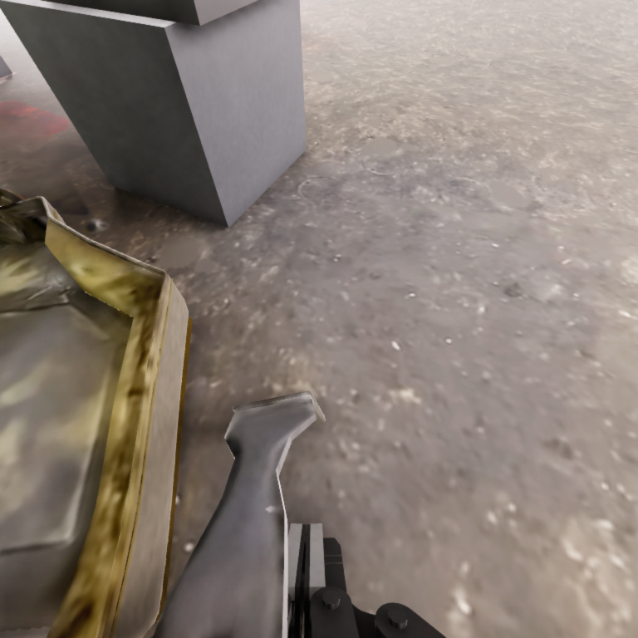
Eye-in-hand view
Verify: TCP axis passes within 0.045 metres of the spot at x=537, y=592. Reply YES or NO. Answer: NO
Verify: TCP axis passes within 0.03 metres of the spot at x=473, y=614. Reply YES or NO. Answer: NO
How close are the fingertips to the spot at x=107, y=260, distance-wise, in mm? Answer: 188
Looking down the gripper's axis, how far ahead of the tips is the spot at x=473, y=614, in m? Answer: 0.006
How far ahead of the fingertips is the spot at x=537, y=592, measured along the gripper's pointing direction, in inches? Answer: 0.3
